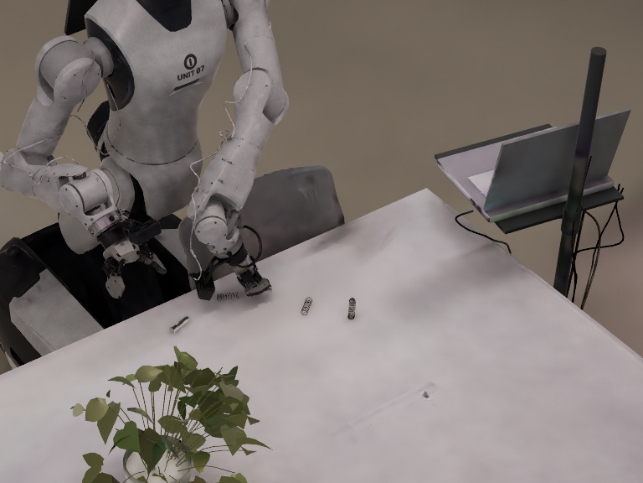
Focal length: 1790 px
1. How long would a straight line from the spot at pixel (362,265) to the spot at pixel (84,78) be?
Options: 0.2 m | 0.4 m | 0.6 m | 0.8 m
0.8 m
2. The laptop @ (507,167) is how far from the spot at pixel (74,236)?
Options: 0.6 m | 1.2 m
1.2 m
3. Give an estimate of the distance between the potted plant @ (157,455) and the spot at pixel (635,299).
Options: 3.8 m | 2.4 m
2.4 m
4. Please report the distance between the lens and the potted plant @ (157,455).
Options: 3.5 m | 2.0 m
3.5 m
